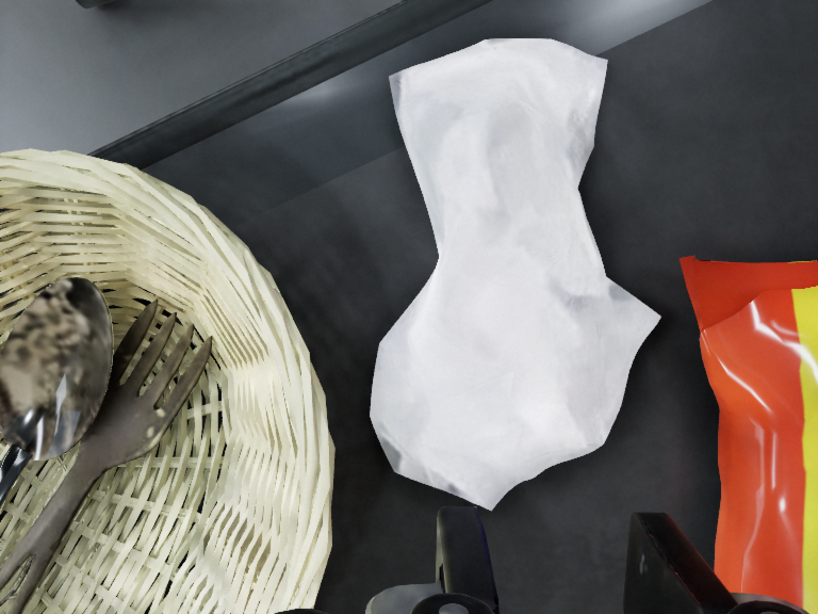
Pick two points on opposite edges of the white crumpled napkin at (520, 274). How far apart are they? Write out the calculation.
Physical size ≈ 12.6 cm
Endpoints: (508, 491), (534, 38)
Size in the image = √((534 - 508)² + (491 - 38)²) = 454 px
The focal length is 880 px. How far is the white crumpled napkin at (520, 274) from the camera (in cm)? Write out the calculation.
Distance = focal length × physical size / size in the image = 880 × 12.6 / 454 = 24.4 cm
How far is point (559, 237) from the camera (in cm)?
23.5
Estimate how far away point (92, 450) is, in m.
0.255
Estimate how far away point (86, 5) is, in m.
0.997
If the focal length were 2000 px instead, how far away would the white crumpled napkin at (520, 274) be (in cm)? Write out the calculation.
Distance = focal length × physical size / size in the image = 2000 × 12.6 / 454 = 55.5 cm
